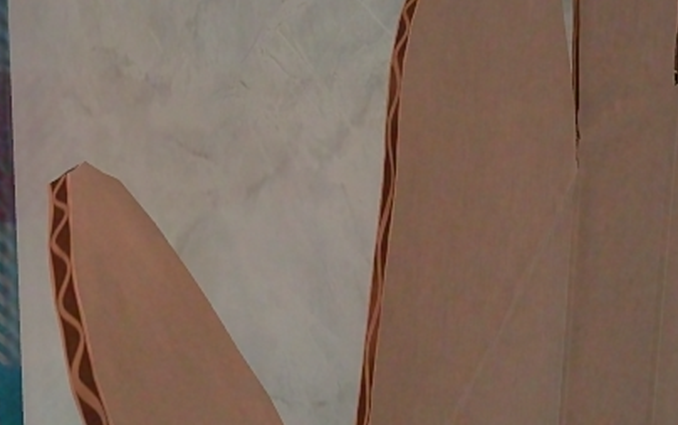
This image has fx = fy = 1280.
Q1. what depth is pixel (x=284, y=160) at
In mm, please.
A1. 492 mm or so.

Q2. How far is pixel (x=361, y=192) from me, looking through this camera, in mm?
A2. Estimated at 457 mm.

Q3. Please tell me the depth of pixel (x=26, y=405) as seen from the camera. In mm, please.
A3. 699 mm or so.

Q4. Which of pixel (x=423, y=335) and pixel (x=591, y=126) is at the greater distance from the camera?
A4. Pixel (x=591, y=126), I'd say.

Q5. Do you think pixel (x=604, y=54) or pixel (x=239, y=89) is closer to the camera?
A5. The nearer one is pixel (x=604, y=54).

